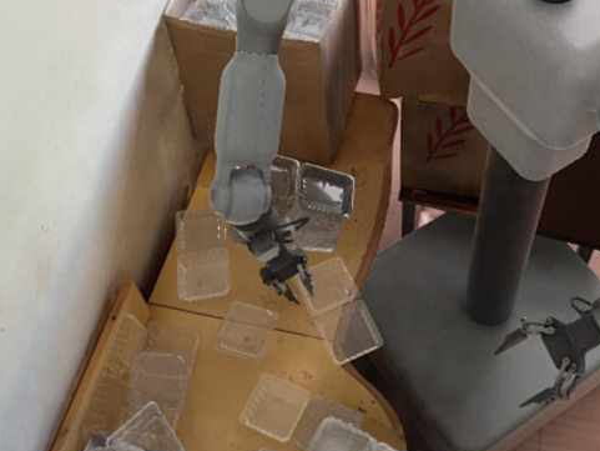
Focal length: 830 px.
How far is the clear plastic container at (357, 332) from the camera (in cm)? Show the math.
Actual span ~ 19.8 cm
Opposite edges: (317, 264), (359, 355)
Span in pixels = sqrt((359 - 317)**2 + (355 - 264)**2) = 100 px
Distance from the camera = focal length * actual span / span in pixels = 830 * 19.8 / 100 = 164.3 cm
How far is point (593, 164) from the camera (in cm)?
222.5
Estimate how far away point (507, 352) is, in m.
2.064
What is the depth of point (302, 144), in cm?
179.7
